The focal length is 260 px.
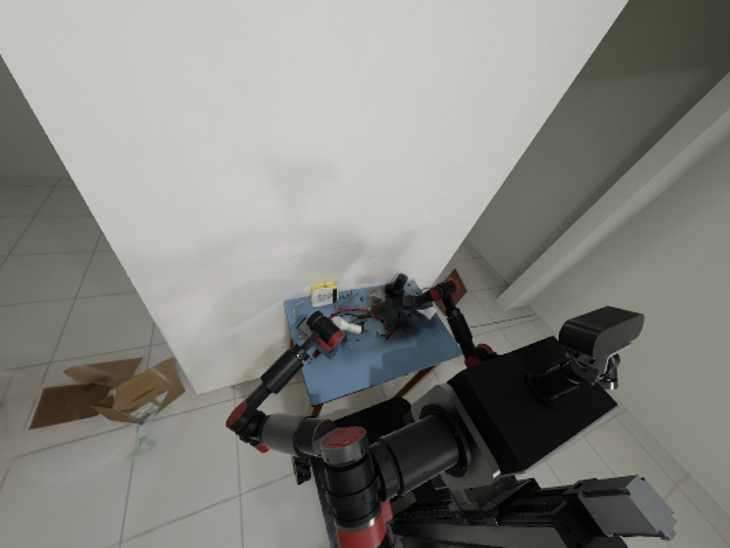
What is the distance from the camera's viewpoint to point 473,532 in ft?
1.996

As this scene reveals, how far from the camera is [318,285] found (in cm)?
111.7

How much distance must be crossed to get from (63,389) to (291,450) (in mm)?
1503

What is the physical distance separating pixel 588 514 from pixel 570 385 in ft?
0.671

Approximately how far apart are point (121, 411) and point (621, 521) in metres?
1.715

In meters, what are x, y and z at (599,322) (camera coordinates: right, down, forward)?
(0.336, 0.072, 0.384)

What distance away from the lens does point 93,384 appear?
1205 millimetres

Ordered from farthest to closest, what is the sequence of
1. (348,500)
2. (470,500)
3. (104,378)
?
(104,378), (470,500), (348,500)

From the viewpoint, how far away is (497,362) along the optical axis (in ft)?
1.683

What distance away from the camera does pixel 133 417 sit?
1209 millimetres

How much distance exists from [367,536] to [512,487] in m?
0.468

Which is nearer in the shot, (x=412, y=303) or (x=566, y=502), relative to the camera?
(x=566, y=502)

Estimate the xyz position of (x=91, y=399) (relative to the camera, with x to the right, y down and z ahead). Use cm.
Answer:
(-134.4, 62.0, 119.6)

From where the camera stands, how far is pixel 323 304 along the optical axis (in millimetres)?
1128

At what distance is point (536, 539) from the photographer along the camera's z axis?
47.0 cm

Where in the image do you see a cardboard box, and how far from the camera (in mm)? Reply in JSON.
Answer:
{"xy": [70, 406], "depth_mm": 1159}

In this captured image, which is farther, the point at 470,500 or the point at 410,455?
the point at 470,500

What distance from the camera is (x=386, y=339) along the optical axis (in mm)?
1096
